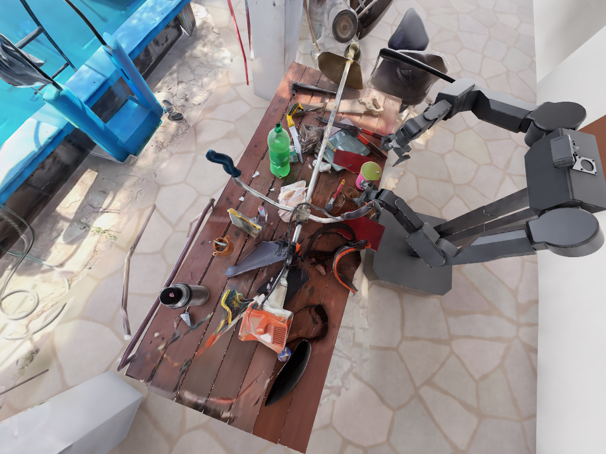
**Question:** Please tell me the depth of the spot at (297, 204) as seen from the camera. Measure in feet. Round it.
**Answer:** 3

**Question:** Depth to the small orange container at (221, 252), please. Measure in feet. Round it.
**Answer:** 3

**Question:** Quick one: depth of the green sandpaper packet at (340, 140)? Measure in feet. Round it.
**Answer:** 4

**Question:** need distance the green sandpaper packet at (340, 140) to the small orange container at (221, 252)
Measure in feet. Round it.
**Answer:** 3

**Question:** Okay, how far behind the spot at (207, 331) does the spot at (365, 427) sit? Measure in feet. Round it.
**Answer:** 2

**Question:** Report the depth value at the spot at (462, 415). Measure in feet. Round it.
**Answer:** 5

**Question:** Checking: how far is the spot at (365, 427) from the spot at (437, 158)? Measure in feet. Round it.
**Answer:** 8

